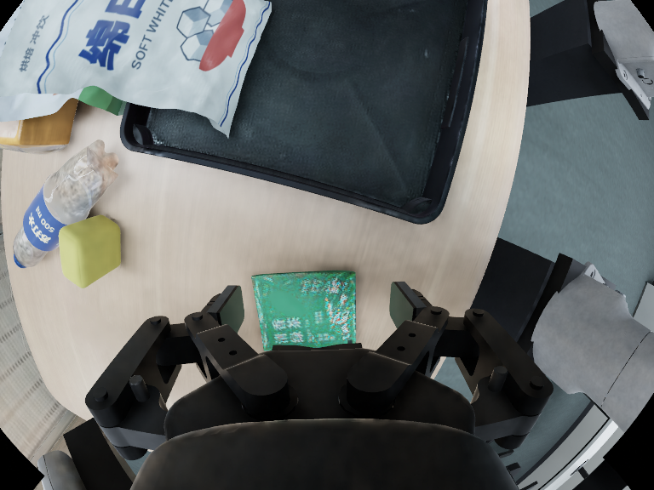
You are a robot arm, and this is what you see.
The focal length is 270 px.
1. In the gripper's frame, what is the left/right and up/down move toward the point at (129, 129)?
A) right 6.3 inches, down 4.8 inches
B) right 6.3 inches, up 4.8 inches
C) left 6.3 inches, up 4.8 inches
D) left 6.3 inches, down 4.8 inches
C)
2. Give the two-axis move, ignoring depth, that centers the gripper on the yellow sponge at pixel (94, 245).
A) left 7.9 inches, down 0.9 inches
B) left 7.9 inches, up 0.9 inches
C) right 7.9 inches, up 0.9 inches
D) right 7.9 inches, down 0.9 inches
B)
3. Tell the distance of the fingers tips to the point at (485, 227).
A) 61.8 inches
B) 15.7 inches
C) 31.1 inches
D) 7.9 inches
D)
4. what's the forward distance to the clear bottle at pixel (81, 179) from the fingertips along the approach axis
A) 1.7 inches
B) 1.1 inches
B)
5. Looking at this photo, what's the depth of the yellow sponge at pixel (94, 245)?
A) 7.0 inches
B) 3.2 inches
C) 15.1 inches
A)
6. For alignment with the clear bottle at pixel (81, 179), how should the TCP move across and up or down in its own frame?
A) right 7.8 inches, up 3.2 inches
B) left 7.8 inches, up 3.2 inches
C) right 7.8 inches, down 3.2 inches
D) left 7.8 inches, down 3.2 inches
B)
